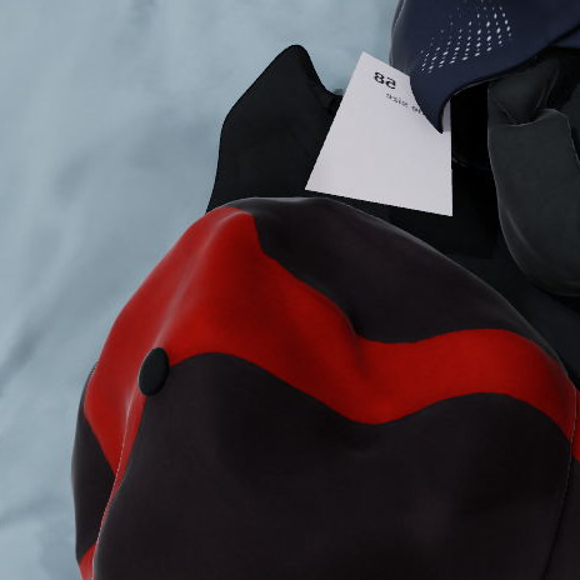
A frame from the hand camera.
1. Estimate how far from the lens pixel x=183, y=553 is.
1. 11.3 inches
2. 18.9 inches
1
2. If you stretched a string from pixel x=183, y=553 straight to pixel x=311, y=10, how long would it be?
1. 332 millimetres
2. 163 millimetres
1
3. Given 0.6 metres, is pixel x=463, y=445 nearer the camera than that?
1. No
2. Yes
2
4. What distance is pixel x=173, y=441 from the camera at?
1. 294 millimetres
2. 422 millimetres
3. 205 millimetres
1
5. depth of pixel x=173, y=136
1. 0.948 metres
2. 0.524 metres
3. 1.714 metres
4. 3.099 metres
2
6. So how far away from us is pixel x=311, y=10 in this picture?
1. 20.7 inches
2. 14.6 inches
1
